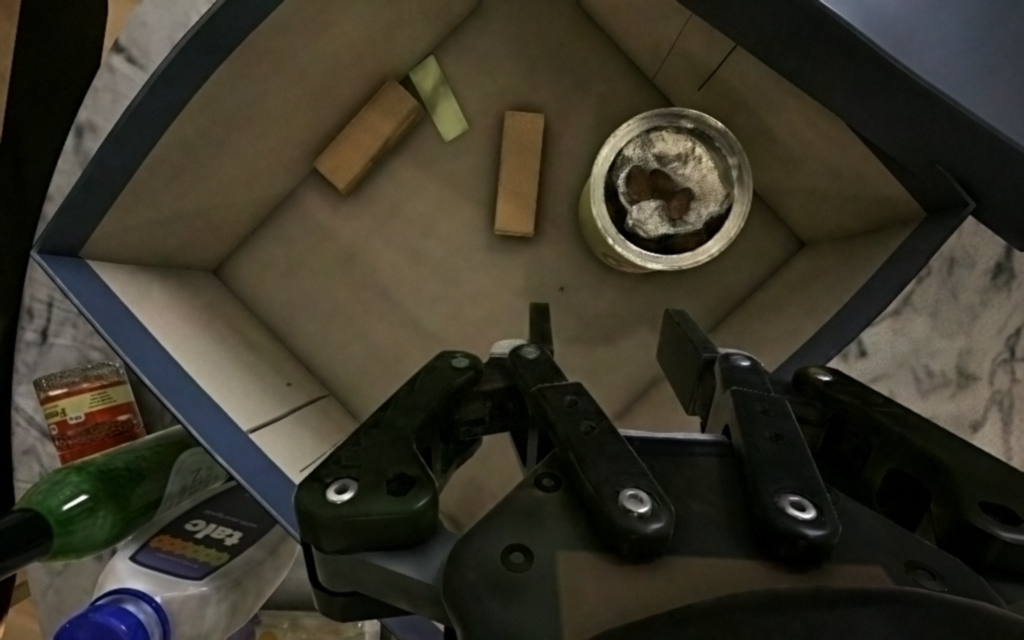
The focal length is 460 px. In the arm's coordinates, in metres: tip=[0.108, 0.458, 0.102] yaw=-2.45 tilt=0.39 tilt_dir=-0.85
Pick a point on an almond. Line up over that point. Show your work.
Almond: pixel (638, 190)
Spot straight below the gripper: (566, 316)
Gap right in the picture ≈ 0.032 m
Gap up in the picture ≈ 0.072 m
Picture right, in the arm's axes = (cos(yaw), sin(yaw)) = (cos(-2.45), sin(-2.45)) = (-0.770, -0.638)
Picture up, in the arm's axes = (-sin(yaw), cos(yaw)) = (0.638, -0.770)
Move = gap right × picture right + gap up × picture up = 0.032 × (-0.770, -0.638) + 0.072 × (0.638, -0.770) = (0.021, -0.076) m
New position = tip + move = (0.108, 0.458) + (0.021, -0.076) = (0.129, 0.382) m
Length of the move = √(0.021² + (-0.076)²) = 0.079 m
Already lined up (within 0.02 m)? 0.079 ≥ 0.02, so no
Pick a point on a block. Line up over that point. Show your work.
Block: pixel (521, 202)
Spot straight below the gripper: (566, 316)
Gap right in the picture ≈ -0.033 m
Gap up in the picture ≈ 0.071 m
Picture right, in the arm's axes = (cos(yaw), sin(yaw)) = (cos(-2.45), sin(-2.45)) = (-0.770, -0.638)
Picture up, in the arm's axes = (-sin(yaw), cos(yaw)) = (0.638, -0.770)
Move = gap right × picture right + gap up × picture up = -0.033 × (-0.770, -0.638) + 0.071 × (0.638, -0.770) = (0.071, -0.034) m
New position = tip + move = (0.108, 0.458) + (0.071, -0.034) = (0.179, 0.424) m
Length of the move = √(0.071² + (-0.034)²) = 0.079 m
Already lined up (within 0.02 m)? 0.079 ≥ 0.02, so no
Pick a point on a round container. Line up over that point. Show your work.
Round container: pixel (711, 179)
Spot straight below the gripper: (566, 316)
Gap right in the picture ≈ 0.074 m
Gap up in the picture ≈ 0.082 m
Picture right, in the arm's axes = (cos(yaw), sin(yaw)) = (cos(-2.45), sin(-2.45)) = (-0.770, -0.638)
Picture up, in the arm's axes = (-sin(yaw), cos(yaw)) = (0.638, -0.770)
Move = gap right × picture right + gap up × picture up = 0.074 × (-0.770, -0.638) + 0.082 × (0.638, -0.770) = (-0.005, -0.110) m
New position = tip + move = (0.108, 0.458) + (-0.005, -0.110) = (0.103, 0.348) m
Length of the move = √((-0.005)² + (-0.110)²) = 0.110 m
Already lined up (within 0.02 m)? 0.110 ≥ 0.02, so no
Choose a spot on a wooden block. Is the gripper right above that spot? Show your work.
Wooden block: pixel (394, 108)
Spot straight below the gripper: (566, 316)
Gap right in the picture ≈ -0.116 m
Gap up in the picture ≈ 0.128 m
Picture right, in the arm's axes = (cos(yaw), sin(yaw)) = (cos(-2.45), sin(-2.45)) = (-0.770, -0.638)
Picture up, in the arm's axes = (-sin(yaw), cos(yaw)) = (0.638, -0.770)
Move = gap right × picture right + gap up × picture up = -0.116 × (-0.770, -0.638) + 0.128 × (0.638, -0.770) = (0.171, -0.025) m
New position = tip + move = (0.108, 0.458) + (0.171, -0.025) = (0.279, 0.433) m
Length of the move = √(0.171² + (-0.025)²) = 0.173 m
Lined up (within 0.02 m)? 0.173 ≥ 0.02, so no
